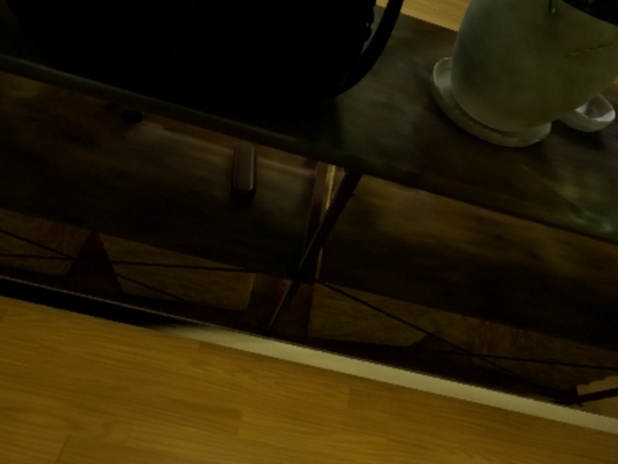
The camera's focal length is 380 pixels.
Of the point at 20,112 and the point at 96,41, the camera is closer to the point at 96,41.
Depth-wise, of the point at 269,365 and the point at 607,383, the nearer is the point at 269,365.
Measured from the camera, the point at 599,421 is 106.3cm away.
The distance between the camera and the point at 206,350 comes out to 100.5cm.
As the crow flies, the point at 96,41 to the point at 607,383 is 163.0cm.
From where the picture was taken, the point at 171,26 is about 30.9cm away.
